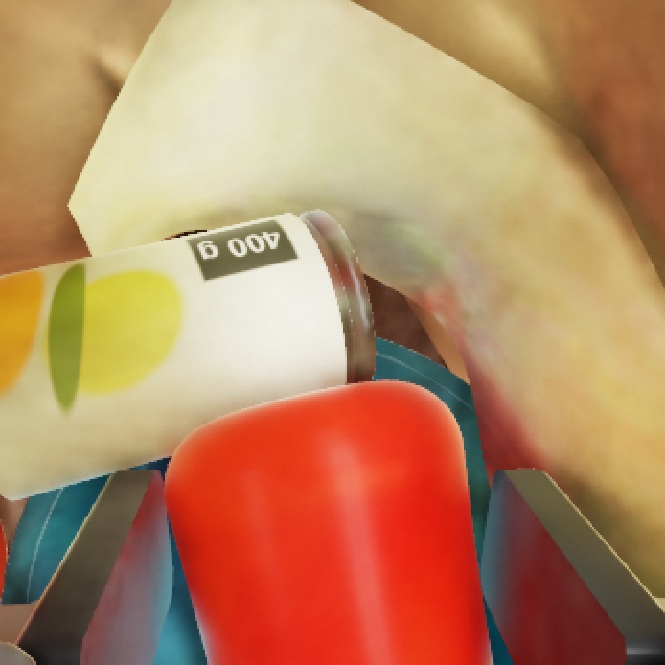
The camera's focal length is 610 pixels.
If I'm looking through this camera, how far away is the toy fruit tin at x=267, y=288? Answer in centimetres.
8.0 centimetres.
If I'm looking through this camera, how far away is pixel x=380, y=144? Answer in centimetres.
8.4 centimetres.
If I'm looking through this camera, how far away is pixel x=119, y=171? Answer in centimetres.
8.4 centimetres.
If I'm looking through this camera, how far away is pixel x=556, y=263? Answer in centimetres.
7.9 centimetres.
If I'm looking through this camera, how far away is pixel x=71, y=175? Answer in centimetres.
9.3 centimetres.
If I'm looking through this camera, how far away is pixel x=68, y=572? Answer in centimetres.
5.7 centimetres.
